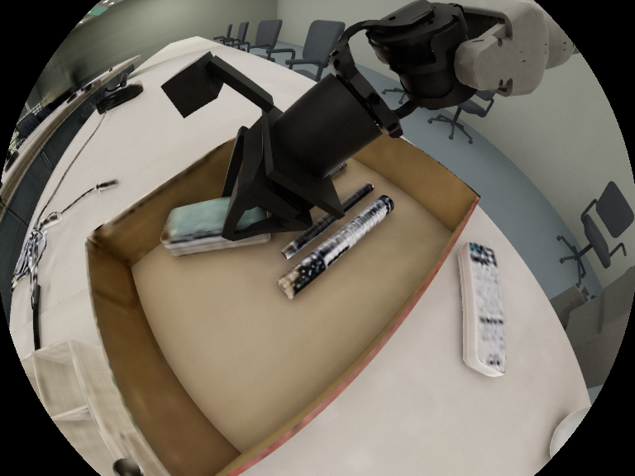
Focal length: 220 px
I need to know: is the dark slim rod at pixel 311,235 nearer the camera than the green rectangular block at pixel 196,231 is? Write 1 for yes and 0 for no. 0
Can you tell how far the white remote control at pixel 489,321 is from the camera, in inches? Digits only. 6.2
Report the depth value at the surface at 241,305. In inches, please. Digits only. 7.0
Distance between the green rectangular block at pixel 196,231 and the dark slim rod at pixel 311,235 please
In inches, please. Digits only. 4.2
Let me know whether the surface at 317,292 is farther from the camera than 4 inches. Write 1 for yes and 0 for no. 1
